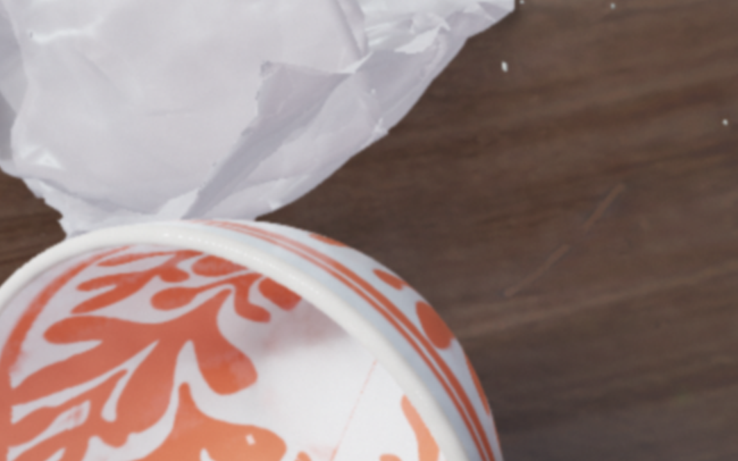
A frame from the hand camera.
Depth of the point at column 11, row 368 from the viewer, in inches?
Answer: 6.0 inches.
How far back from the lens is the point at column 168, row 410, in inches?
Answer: 7.1 inches.
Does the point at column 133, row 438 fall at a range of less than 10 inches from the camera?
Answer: Yes.
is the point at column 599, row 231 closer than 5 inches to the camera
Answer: No.
